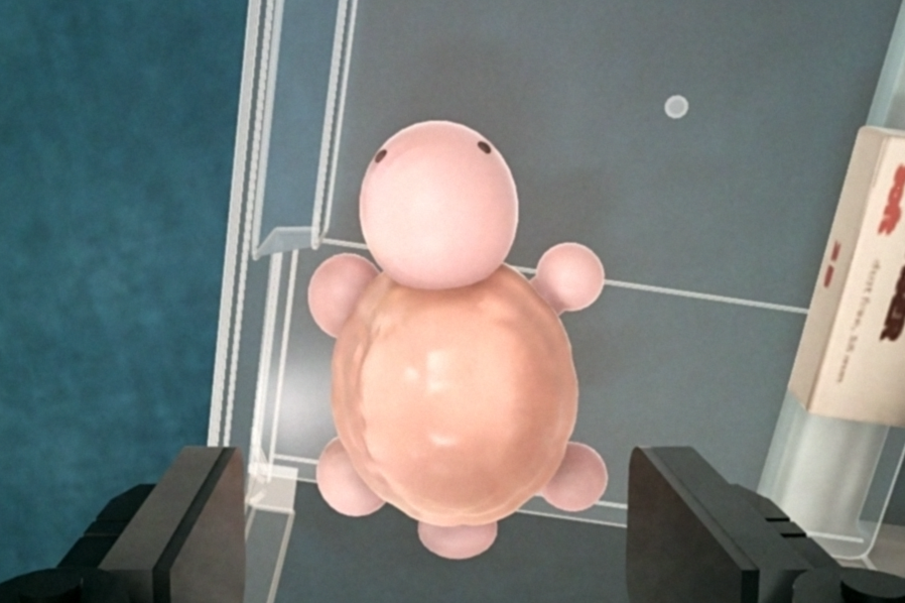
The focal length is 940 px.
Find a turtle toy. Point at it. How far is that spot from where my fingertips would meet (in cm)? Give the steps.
Where the fingertips would meet: pixel (437, 530), depth ≈ 11.8 cm
Turtle toy: pixel (477, 426), depth ≈ 16.6 cm
Ahead = object depth − fingertip depth = 16.6 − 11.8 = 4.8 cm
Right of the fingertips ≈ 0.9 cm
Down from the fingertips ≈ -0.5 cm
Straight-line distance = √(ahead² + right² + down²) = √(4.8² + 0.9² + (-0.5)²) = 4.9 cm
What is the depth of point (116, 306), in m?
0.213
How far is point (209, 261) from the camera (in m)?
0.209
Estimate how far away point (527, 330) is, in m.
0.172
